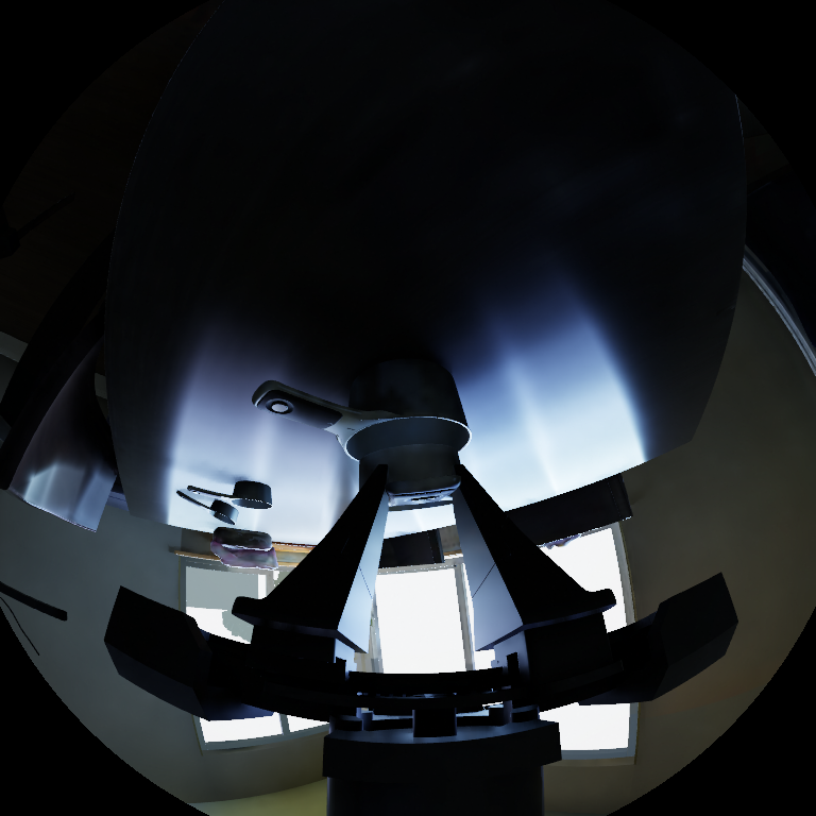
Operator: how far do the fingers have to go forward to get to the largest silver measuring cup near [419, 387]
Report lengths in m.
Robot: 0.070 metres
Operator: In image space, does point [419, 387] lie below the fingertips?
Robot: no
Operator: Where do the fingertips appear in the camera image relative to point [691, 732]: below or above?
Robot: above
